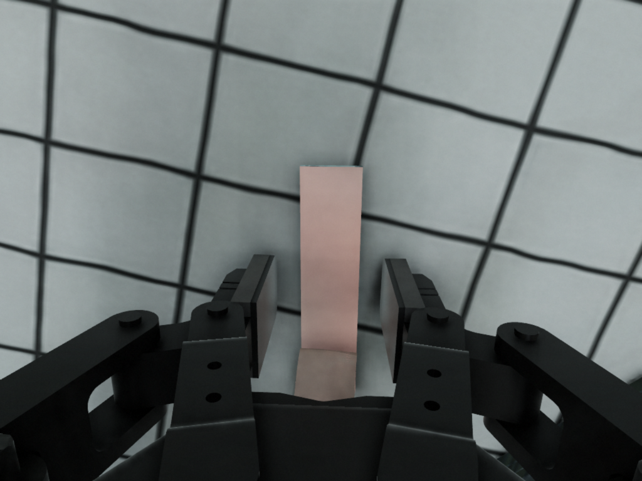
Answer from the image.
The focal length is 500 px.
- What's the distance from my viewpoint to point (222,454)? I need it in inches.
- 2.5 inches
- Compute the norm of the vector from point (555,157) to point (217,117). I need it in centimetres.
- 10.0 centimetres
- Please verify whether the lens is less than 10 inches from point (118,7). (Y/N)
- Y
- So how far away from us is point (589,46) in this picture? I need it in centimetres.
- 13.6 centimetres
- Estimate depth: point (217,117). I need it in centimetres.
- 14.6 centimetres
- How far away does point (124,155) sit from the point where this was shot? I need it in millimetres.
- 150 millimetres
